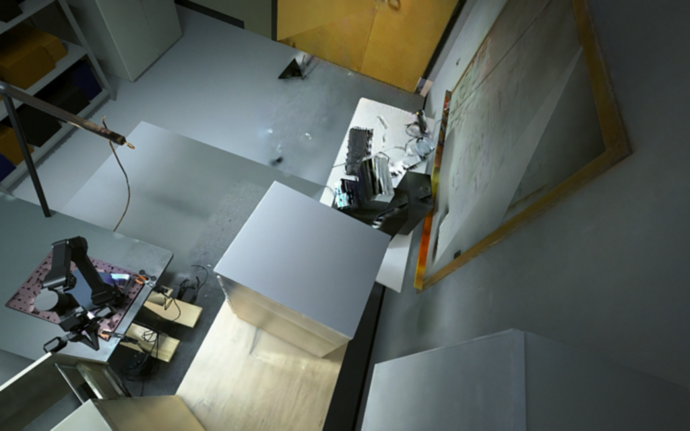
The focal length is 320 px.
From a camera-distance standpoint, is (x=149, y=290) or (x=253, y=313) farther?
(x=149, y=290)

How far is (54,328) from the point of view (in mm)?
1365

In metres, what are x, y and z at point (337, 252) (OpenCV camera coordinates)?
(-0.026, 0.123, 1.064)

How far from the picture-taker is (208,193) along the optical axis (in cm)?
278.1

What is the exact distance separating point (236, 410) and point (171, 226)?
67.29 inches

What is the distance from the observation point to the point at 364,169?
1.688 meters

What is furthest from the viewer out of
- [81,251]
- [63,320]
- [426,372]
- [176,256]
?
[176,256]

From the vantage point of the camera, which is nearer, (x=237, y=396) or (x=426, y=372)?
(x=426, y=372)

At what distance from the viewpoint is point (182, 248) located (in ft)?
8.243

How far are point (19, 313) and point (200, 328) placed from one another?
3.444ft

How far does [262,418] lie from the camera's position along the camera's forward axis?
4.477 ft

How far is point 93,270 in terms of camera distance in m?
1.278

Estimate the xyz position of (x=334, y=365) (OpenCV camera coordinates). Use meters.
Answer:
(-0.050, 0.718, 1.522)

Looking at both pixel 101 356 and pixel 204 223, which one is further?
pixel 204 223

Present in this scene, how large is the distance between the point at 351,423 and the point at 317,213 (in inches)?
70.74

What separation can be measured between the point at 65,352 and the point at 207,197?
1.603 m

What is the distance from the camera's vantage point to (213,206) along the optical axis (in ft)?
8.970

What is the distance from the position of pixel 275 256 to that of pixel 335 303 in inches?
9.35

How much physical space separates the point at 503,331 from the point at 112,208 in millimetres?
2952

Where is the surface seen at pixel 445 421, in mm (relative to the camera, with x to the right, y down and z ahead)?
(182, 371, 573)

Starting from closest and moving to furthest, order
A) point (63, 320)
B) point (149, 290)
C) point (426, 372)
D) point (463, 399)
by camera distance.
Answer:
point (463, 399) → point (426, 372) → point (63, 320) → point (149, 290)

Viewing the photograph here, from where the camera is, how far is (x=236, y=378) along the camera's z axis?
1414mm

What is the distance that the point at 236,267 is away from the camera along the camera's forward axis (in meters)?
0.970
